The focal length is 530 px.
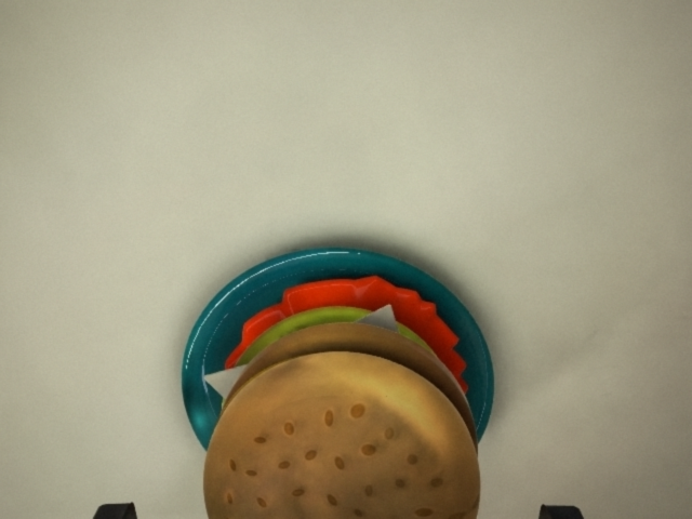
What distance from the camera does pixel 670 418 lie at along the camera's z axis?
0.614 ft

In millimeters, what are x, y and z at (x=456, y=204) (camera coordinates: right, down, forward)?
(33, -16, 160)

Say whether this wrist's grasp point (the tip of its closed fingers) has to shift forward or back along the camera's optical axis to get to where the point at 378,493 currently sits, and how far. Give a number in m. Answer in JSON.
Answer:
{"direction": "back", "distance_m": 0.019}

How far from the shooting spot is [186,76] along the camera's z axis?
0.148 m

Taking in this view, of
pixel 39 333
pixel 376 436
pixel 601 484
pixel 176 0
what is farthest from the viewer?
pixel 601 484

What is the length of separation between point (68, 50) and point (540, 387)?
179 millimetres

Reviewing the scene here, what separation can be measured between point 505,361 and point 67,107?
0.156m

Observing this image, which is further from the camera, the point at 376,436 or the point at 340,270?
the point at 340,270

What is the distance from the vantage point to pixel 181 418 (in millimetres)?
187

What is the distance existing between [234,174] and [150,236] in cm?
3.3

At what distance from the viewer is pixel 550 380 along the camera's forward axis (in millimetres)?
182

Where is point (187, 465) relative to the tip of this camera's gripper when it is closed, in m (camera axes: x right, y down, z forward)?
(-0.057, 0.020, 0.066)

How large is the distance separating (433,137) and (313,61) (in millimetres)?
40

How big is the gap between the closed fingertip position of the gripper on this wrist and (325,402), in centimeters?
3.0

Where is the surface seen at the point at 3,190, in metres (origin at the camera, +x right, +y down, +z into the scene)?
(-0.103, -0.021, 0.159)

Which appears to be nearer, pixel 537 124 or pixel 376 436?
pixel 376 436

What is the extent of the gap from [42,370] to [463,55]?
6.63 inches

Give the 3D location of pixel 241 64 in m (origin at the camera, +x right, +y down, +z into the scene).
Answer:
(-0.029, -0.054, 0.147)

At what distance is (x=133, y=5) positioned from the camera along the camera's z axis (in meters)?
0.142

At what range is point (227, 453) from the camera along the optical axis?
11.6 cm

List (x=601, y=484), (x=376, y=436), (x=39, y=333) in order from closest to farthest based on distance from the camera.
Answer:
(x=376, y=436) → (x=39, y=333) → (x=601, y=484)

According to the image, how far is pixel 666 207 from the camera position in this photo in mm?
161

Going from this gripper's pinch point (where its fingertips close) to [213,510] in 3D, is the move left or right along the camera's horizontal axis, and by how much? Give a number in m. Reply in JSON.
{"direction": "left", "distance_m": 0.029}

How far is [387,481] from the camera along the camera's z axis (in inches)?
4.31

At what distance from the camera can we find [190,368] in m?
0.167

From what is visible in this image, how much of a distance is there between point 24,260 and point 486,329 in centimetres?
14.9

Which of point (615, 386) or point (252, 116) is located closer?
point (252, 116)
